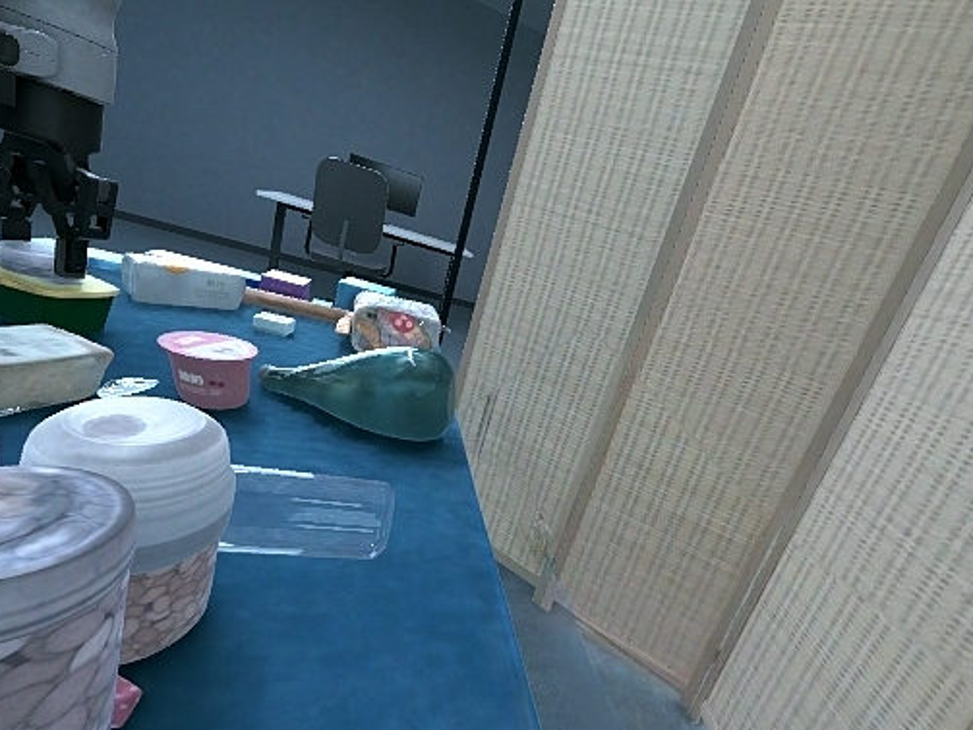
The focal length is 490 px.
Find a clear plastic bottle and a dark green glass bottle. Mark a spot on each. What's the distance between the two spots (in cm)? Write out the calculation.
Clear plastic bottle: pixel (262, 502), depth ≈ 28.5 cm
Dark green glass bottle: pixel (397, 397), depth ≈ 46.6 cm
Gap in the image plane ≈ 6.1 cm
Depth gap = 46.6 − 28.5 = 18.1 cm
Total distance = √(gap in the image plane² + depth gap²) = √(6.1² + 18.1²) = 19.1 cm
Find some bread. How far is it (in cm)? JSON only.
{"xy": [20, 378], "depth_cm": 35.4}
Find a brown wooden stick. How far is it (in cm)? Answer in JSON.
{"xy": [293, 304], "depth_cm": 79.9}
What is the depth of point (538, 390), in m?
1.390
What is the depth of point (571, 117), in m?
1.265
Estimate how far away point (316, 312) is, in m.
0.812
